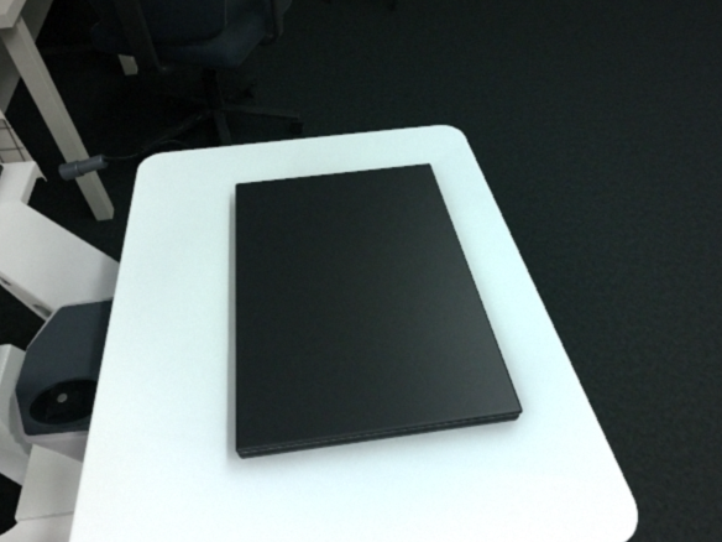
camera depth of the spot at pixel [584, 386] - 136.5 cm
the spot at pixel [511, 462]-to-spot at pixel [161, 45] depth gap - 114.0 cm
depth of the laptop computer at [330, 361] - 46.1 cm
nearer item, the spot at pixel [179, 480] vs the spot at pixel [30, 404] - the spot at pixel [179, 480]
the spot at pixel [276, 412] z-depth - 43.0 cm
the spot at pixel [287, 180] observed depth - 61.7 cm
